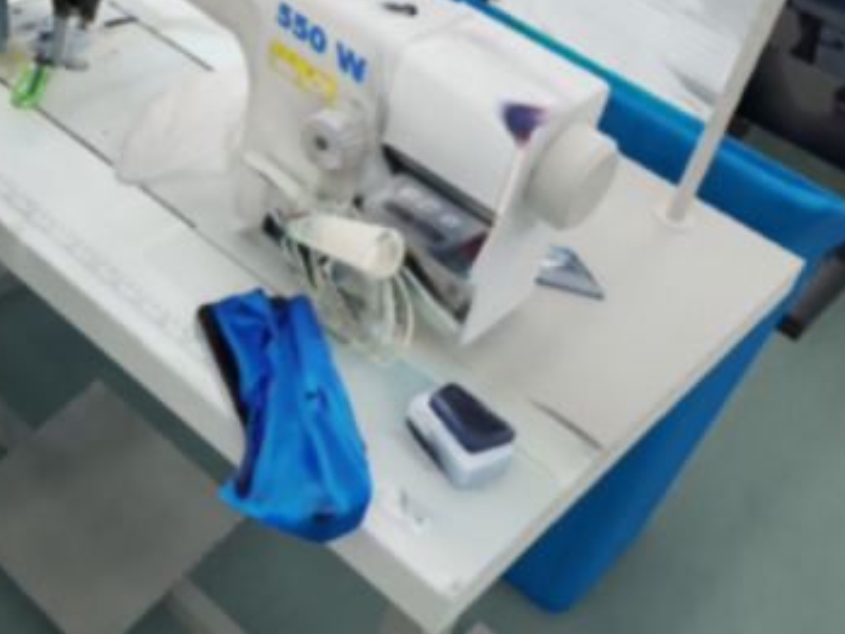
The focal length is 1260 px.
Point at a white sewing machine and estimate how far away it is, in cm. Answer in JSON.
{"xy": [332, 6], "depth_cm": 89.7}
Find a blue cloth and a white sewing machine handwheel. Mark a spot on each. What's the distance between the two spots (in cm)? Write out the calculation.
Blue cloth: at (289, 480), depth: about 79.3 cm
White sewing machine handwheel: at (587, 173), depth: about 82.5 cm
Gap in the image plane: about 27.4 cm
Depth gap = 82.5 - 79.3 = 3.2 cm
Total distance = sqrt(gap in the image plane^2 + depth gap^2) = sqrt(27.4^2 + 3.2^2) = 27.6 cm
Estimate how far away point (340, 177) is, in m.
0.94
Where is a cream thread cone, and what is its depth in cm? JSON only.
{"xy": [374, 252], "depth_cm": 86.1}
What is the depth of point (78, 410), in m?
1.65
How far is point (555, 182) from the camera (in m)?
0.83
